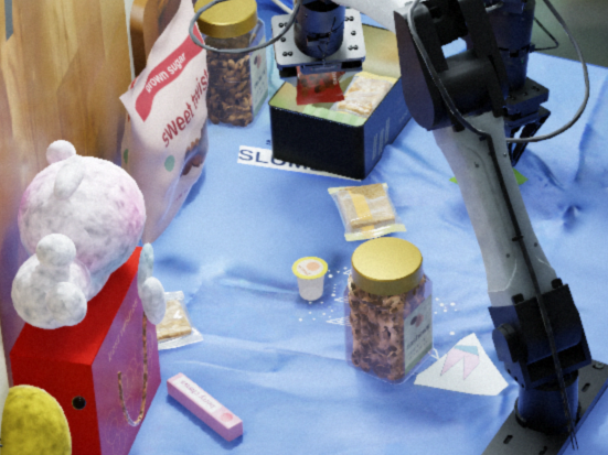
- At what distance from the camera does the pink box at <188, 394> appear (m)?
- around 2.85 m
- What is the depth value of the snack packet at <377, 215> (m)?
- around 3.08 m
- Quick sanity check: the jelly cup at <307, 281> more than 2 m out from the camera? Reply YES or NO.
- YES
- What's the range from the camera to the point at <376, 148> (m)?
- around 3.19 m
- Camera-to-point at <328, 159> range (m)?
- around 3.17 m
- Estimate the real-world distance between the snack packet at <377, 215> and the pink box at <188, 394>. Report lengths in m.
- around 0.36 m
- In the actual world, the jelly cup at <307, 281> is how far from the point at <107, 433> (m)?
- around 0.36 m
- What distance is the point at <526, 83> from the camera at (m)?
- around 3.08 m
